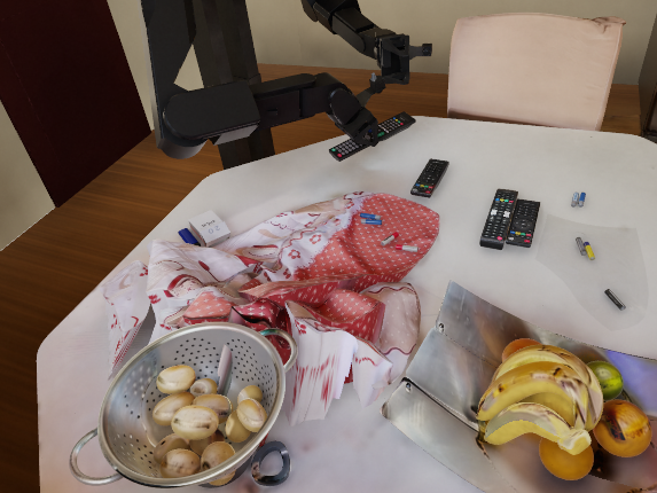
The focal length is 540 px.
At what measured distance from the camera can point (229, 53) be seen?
1.409 metres

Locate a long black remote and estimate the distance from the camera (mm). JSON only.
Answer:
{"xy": [399, 123], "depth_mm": 1266}

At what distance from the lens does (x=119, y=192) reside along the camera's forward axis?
9.249ft

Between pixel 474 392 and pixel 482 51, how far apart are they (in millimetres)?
932

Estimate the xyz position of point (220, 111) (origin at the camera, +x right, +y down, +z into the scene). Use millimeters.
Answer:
(-190, -238, 961)

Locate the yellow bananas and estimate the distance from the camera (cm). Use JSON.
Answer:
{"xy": [525, 378], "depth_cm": 67.2}

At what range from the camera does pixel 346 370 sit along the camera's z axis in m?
0.778

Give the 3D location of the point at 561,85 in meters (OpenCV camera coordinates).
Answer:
(0.575, -0.397, 1.329)

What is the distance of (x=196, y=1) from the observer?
123.8 cm

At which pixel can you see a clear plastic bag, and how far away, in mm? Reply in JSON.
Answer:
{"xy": [580, 252], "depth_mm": 988}

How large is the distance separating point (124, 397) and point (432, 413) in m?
0.411

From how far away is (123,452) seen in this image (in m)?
0.659

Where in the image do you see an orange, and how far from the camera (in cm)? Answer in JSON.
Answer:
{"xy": [622, 433], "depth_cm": 65.1}

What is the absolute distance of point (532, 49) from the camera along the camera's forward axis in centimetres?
131.2

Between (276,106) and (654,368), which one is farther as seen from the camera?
(276,106)

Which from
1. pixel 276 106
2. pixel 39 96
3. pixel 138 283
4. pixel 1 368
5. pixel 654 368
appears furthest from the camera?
pixel 39 96

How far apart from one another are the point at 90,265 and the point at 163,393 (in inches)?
70.99

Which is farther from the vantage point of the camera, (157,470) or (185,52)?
(185,52)

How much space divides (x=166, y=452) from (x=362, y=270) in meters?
0.471

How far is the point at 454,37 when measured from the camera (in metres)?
1.375

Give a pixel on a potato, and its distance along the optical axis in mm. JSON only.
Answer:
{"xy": [185, 423], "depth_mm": 680}

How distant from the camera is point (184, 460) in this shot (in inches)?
25.91
